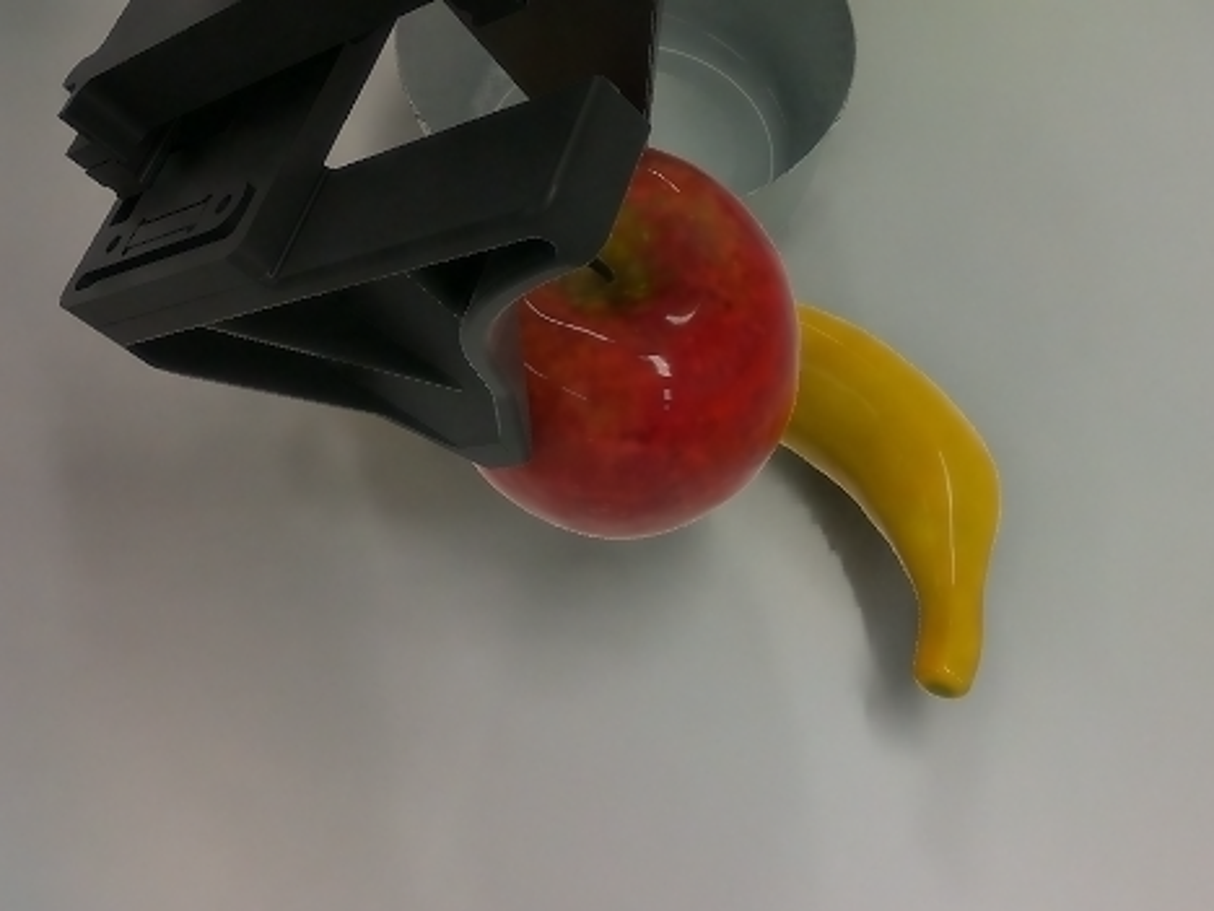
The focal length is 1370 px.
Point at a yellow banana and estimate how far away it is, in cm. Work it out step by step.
Position in the image: (852, 403)
Edges: (805, 306), (982, 619)
Size in pixels = sqrt((982 - 805)^2 + (619 - 306)^2) = 360 px
True size ≈ 8.7 cm
Distance = focal length * true size / size in pixels = 1370 * 8.7 / 360 = 33.1 cm
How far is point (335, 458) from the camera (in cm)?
35.2
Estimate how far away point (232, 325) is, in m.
0.202
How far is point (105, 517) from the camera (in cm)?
34.1
